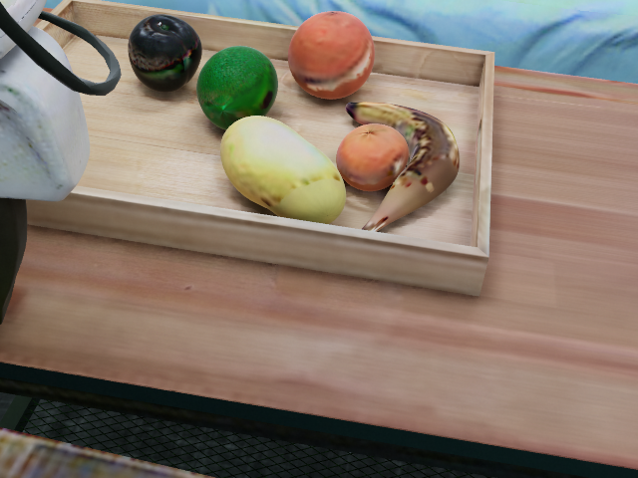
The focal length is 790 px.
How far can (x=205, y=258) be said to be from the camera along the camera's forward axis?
54.1 centimetres

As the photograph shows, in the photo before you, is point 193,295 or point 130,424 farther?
point 130,424

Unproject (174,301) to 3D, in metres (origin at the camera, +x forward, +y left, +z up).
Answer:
(0.509, 0.093, -0.040)

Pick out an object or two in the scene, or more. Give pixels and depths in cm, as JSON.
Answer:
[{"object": "green lime", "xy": [247, 72], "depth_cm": 61.5}, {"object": "large reddish-orange fruit", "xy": [326, 53], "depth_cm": 65.4}, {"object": "brown spotted banana", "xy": [411, 186], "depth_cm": 56.9}, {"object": "black plum", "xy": [177, 55], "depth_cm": 66.3}, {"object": "yellow mango", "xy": [288, 163], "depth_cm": 53.4}, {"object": "small orange tangerine", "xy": [369, 157], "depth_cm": 57.3}]

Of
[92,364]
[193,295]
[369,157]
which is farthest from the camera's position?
[369,157]

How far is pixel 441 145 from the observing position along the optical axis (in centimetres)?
59.5

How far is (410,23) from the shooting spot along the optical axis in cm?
98.6

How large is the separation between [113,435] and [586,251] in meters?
0.669

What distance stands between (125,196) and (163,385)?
14.1 cm

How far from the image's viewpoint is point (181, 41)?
0.666m

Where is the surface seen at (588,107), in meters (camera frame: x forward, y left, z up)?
(0.722, -0.249, 0.122)

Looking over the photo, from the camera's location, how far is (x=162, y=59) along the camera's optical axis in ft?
2.164

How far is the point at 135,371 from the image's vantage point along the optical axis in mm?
464

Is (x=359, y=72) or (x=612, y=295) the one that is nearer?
(x=612, y=295)

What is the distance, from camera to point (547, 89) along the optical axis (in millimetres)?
743

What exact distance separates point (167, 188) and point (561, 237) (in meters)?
0.294

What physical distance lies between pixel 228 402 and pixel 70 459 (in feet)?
0.486

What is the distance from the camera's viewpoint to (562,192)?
0.619 m
